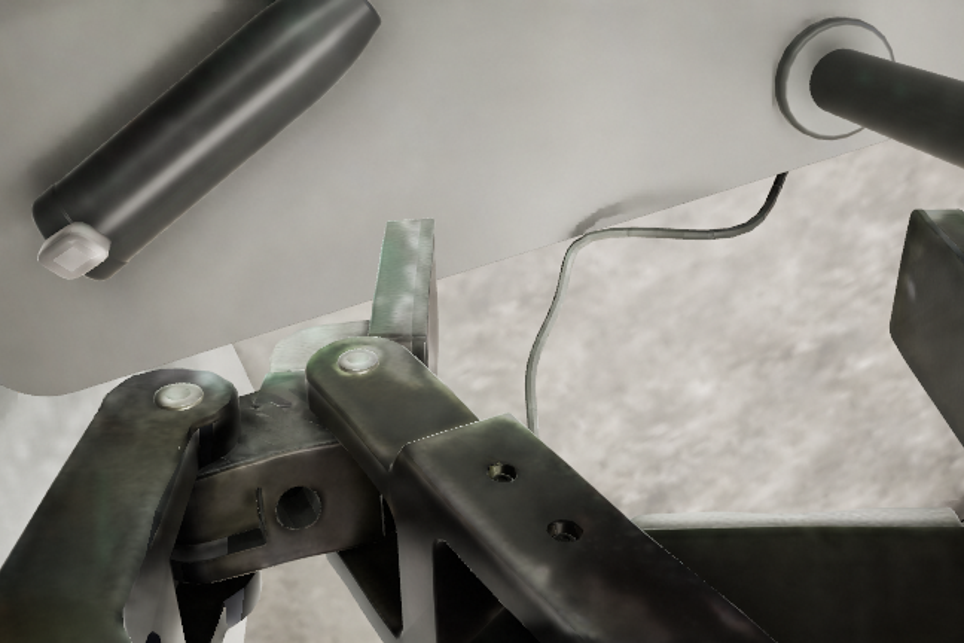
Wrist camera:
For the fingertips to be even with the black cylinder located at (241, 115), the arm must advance 240 mm.
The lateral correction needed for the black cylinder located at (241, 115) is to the left.
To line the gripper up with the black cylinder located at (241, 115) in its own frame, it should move 109 mm left and 60 mm down.
